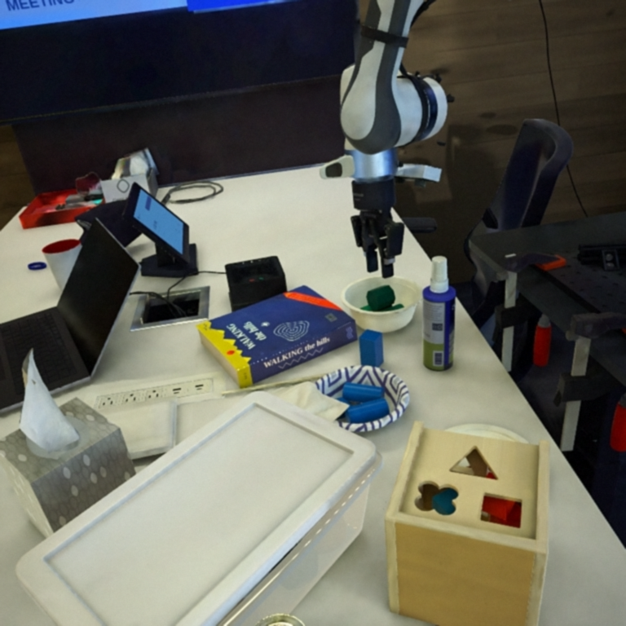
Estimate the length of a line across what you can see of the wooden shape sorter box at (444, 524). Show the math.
Physical size ≈ 14.0 cm
Edge pixels: (384, 516), (548, 540)
Size in the image = √((548 − 384)² + (540 − 516)²) = 166 px
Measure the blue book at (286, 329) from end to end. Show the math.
Physical size ≈ 24.7 cm
Edge pixels: (215, 358), (340, 308)
Size in the image = √((340 − 215)² + (358 − 308)²) = 135 px
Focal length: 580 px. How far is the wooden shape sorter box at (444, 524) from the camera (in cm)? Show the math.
Depth = focal length × physical size / size in the image = 580 × 14.0 / 166 = 48.9 cm
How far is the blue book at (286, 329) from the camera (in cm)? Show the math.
Depth = focal length × physical size / size in the image = 580 × 24.7 / 135 = 106.1 cm
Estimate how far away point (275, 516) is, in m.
0.569
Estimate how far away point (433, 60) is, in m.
2.318
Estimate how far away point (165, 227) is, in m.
1.375
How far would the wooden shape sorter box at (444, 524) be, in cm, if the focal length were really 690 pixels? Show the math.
Depth = focal length × physical size / size in the image = 690 × 14.0 / 166 = 58.2 cm
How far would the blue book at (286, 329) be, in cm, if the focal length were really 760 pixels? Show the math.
Depth = focal length × physical size / size in the image = 760 × 24.7 / 135 = 139.1 cm
